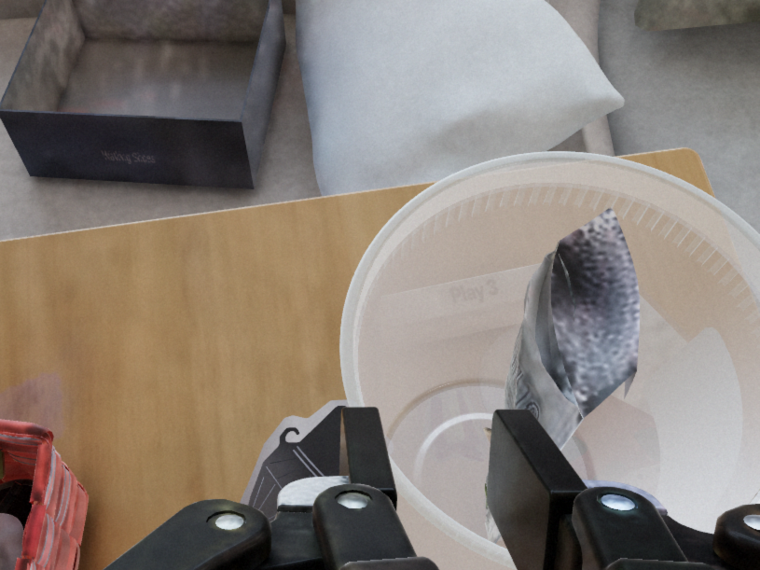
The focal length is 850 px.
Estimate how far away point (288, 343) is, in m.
0.365
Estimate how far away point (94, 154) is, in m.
1.060
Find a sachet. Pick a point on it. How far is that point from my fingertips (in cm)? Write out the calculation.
Where the fingertips would meet: pixel (432, 453), depth ≈ 17.0 cm
Sachet: pixel (554, 377), depth ≈ 22.1 cm
Forward = object depth - fingertip depth = 22.1 - 17.0 = 5.1 cm
Right of the fingertips ≈ 4.1 cm
Down from the fingertips ≈ -1.4 cm
Total distance = √(forward² + right² + down²) = √(5.1² + 4.1² + (-1.4)²) = 6.7 cm
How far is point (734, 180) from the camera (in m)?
0.963
